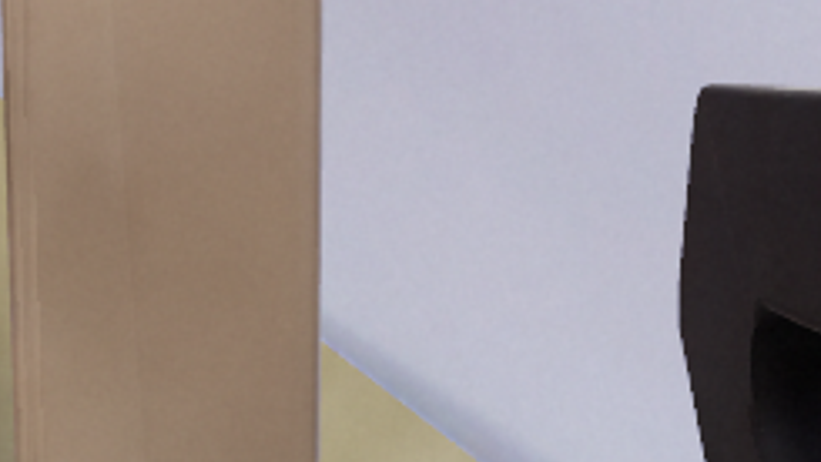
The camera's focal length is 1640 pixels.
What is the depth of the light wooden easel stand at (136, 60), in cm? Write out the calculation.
True span: about 1.8 cm
Edges: (4, 60), (320, 60)
Apparent span = 320 - 4 = 316 px
Depth = focal length * true span / apparent span = 1640 * 1.8 / 316 = 9.3 cm
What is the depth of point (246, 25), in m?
0.093
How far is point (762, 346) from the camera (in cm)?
7.5
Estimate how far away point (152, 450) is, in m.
0.098
